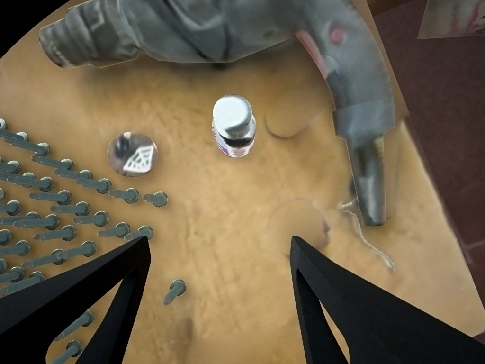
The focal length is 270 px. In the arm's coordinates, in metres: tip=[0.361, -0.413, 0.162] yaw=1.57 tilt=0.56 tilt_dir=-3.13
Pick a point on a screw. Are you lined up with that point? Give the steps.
Screw: pixel (100, 219)
Going straight down, the gripper lands at: (231, 229)
Gap right in the picture ≈ -0.111 m
Gap up in the picture ≈ 0.009 m
Picture right, in the arm's axes = (cos(yaw), sin(yaw)) = (cos(1.57), sin(1.57)) = (0.001, 1.000)
Picture up, in the arm's axes = (-sin(yaw), cos(yaw)) = (-1.000, 0.001)
Move = gap right × picture right + gap up × picture up = -0.111 × (0.001, 1.000) + 0.009 × (-1.000, 0.001) = (-0.009, -0.111) m
New position = tip + move = (0.361, -0.413) + (-0.009, -0.111) = (0.352, -0.524) m
Distance to move = √((-0.009)² + (-0.111)²) = 0.111 m
Lined up (within 0.02 m)? 0.111 ≥ 0.02, so no
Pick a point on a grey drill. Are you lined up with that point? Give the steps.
Grey drill: pixel (211, 37)
Going straight down, the gripper lands at: (231, 229)
Gap right in the picture ≈ -0.015 m
Gap up in the picture ≈ 0.146 m
Picture right, in the arm's axes = (cos(yaw), sin(yaw)) = (cos(1.57), sin(1.57)) = (0.001, 1.000)
Picture up, in the arm's axes = (-sin(yaw), cos(yaw)) = (-1.000, 0.001)
Move = gap right × picture right + gap up × picture up = -0.015 × (0.001, 1.000) + 0.146 × (-1.000, 0.001) = (-0.146, -0.015) m
New position = tip + move = (0.361, -0.413) + (-0.146, -0.015) = (0.215, -0.428) m
Distance to move = √((-0.146)² + (-0.015)²) = 0.147 m
Lined up (within 0.02 m)? 0.147 ≥ 0.02, so no
